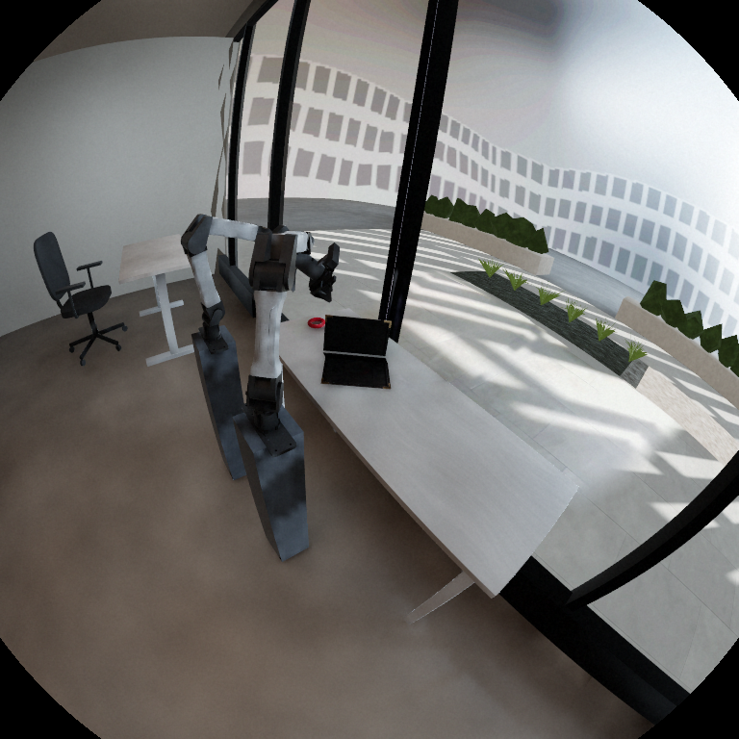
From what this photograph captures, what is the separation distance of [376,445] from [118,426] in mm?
1744

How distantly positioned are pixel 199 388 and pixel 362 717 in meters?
2.052

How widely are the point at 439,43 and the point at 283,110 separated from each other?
1.353 meters

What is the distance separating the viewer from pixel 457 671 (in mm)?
791

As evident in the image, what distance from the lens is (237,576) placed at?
103.2cm

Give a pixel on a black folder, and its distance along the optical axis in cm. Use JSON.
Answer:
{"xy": [347, 329], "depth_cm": 106.1}

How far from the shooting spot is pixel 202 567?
40.35 inches

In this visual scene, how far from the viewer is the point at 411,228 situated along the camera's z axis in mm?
1100

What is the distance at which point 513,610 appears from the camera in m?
1.007

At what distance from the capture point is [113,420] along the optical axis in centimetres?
153.8

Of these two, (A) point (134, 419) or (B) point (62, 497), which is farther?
(A) point (134, 419)

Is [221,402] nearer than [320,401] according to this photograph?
No

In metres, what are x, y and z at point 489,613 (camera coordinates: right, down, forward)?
(0.518, 1.055, 1.004)

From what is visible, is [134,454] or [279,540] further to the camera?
[134,454]

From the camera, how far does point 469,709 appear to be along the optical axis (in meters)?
0.641

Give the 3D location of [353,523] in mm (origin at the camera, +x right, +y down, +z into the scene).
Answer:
(-74, 718, 1342)

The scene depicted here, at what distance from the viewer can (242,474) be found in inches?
56.79

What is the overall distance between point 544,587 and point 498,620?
27.1cm
